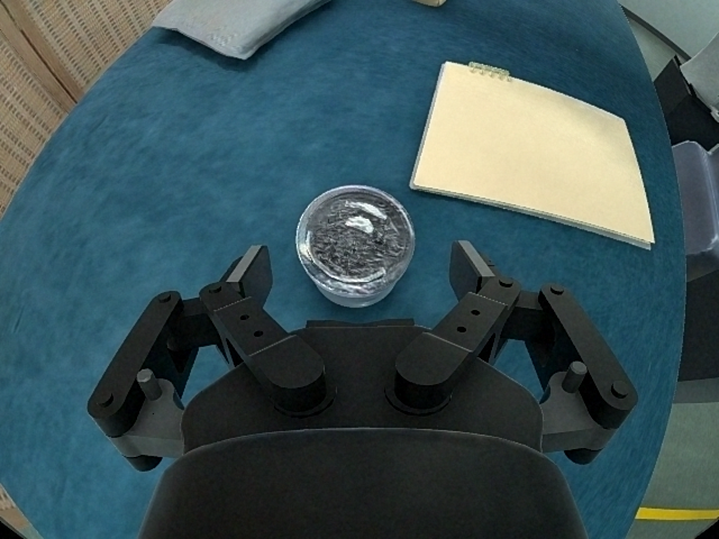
Let me check the distance from the yellow notebook seen at column 500, row 158 to pixel column 358, row 327.
distance from the yellow notebook seen at column 500, row 158 to pixel column 358, row 327 is roughly 192 millimetres
Let me check the distance from pixel column 292, row 65 to pixel column 80, row 250.
distance from pixel column 292, row 65 to pixel column 80, row 250 is roughly 247 millimetres
Let me check the distance from pixel column 167, row 313 to pixel column 326, row 199.
distance from pixel column 167, row 313 to pixel column 326, row 199 is roughly 97 millimetres
Let me check the distance from pixel column 381, row 1 to pixel column 487, row 28.
distance from pixel column 381, row 1 to pixel column 487, row 28 is roughly 130 millimetres
